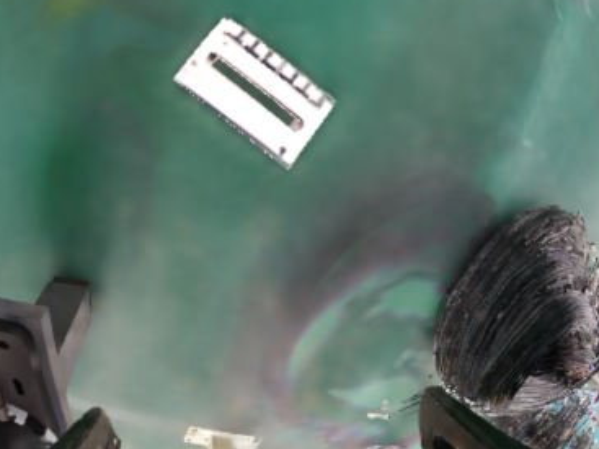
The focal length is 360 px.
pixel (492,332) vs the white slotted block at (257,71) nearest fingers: the white slotted block at (257,71)
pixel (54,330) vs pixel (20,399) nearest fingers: pixel (20,399)
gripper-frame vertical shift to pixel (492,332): 0.135 m down
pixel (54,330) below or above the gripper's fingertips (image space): above
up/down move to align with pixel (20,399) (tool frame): 0.078 m down
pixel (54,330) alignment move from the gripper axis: 0.171 m to the left and 0.097 m down
